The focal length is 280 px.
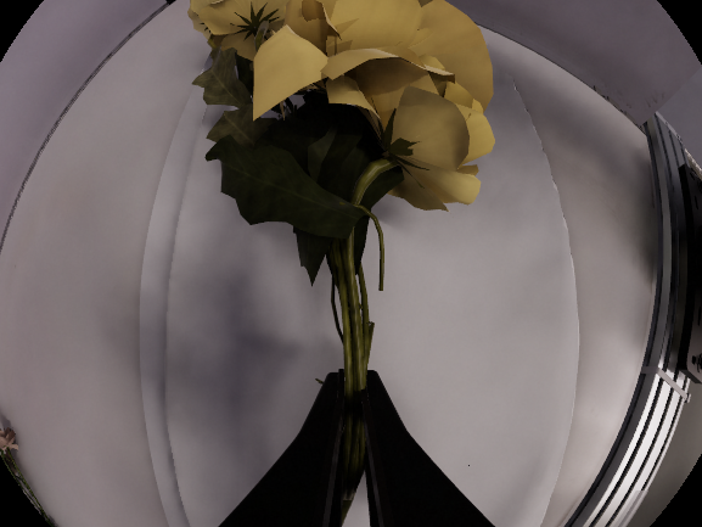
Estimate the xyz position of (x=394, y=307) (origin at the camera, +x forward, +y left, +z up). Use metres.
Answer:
(0.131, -0.021, -0.021)

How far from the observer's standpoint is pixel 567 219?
0.141 m

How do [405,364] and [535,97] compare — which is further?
[535,97]

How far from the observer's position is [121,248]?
149 mm

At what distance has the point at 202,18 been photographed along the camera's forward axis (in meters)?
0.102

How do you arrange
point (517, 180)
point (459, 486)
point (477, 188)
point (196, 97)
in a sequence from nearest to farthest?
point (477, 188)
point (459, 486)
point (517, 180)
point (196, 97)

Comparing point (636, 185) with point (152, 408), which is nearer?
point (152, 408)

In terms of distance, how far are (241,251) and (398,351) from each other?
3.74 inches

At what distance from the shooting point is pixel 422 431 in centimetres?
11.7

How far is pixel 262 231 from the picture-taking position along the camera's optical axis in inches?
5.54

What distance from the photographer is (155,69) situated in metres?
0.192

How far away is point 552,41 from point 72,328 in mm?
512

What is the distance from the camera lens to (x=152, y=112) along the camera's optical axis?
17.5 centimetres

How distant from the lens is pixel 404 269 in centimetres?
13.4

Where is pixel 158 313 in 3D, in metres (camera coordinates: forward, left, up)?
(0.137, 0.115, -0.030)

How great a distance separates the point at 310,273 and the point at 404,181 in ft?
0.150

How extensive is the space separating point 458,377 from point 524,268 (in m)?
0.070

